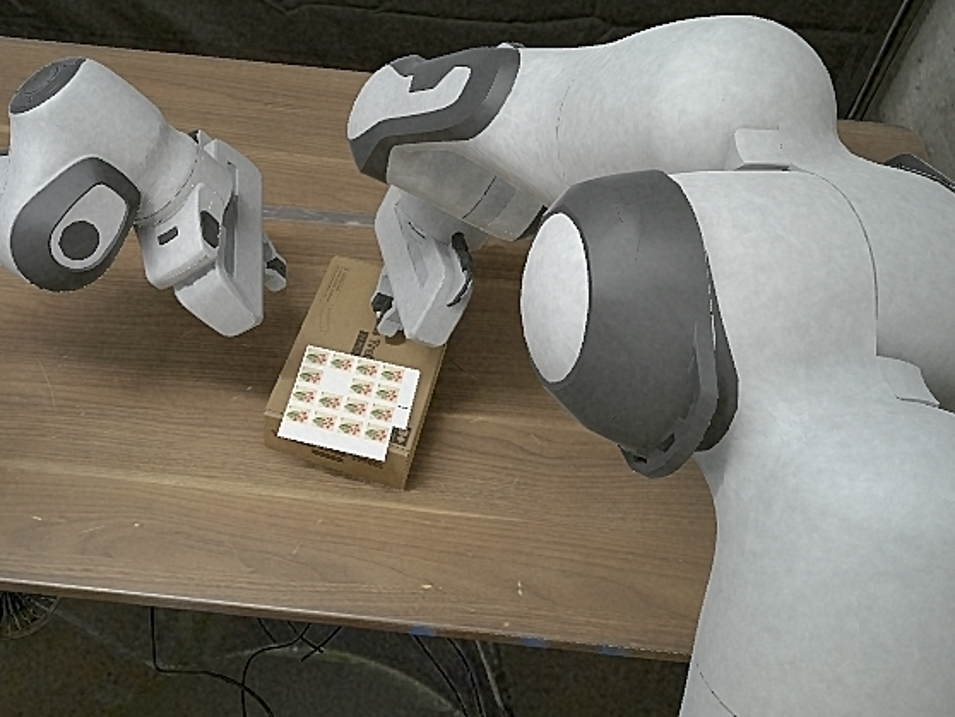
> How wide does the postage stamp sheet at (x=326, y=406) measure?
11.2 cm, roughly.
